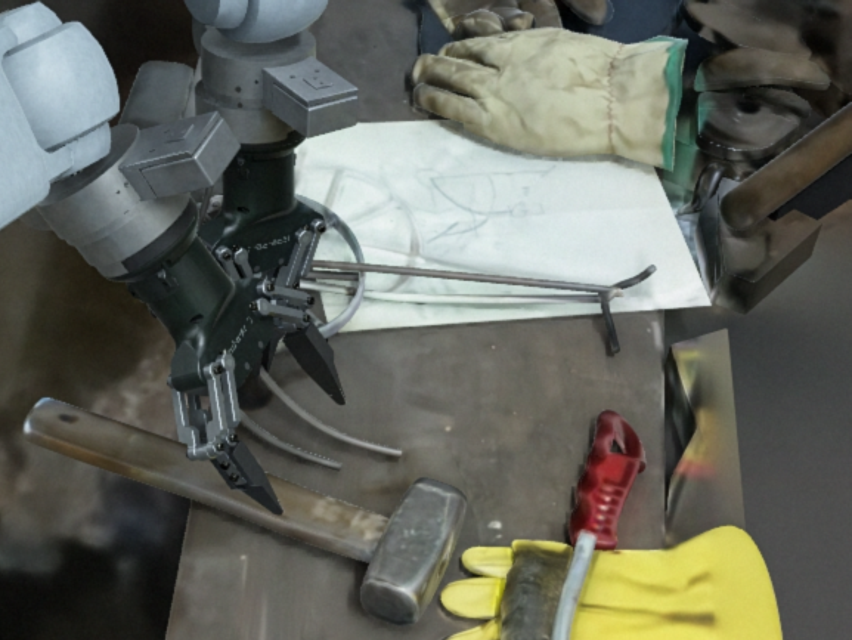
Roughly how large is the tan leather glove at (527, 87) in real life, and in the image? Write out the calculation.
Physical span ≈ 22.8 cm
Edges: (410, 73), (679, 105)
Span in pixels = sqrt((679 - 410)^2 + (105 - 73)^2) = 271 px
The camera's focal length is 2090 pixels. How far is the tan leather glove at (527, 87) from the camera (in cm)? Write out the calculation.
Depth = focal length * physical span / span in pixels = 2090 * 22.8 / 271 = 175.8 cm
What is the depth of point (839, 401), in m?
1.604
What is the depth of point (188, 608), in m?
1.363
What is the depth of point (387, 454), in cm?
145.8
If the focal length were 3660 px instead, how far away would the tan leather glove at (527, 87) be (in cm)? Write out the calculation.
Depth = focal length * physical span / span in pixels = 3660 * 22.8 / 271 = 307.9 cm
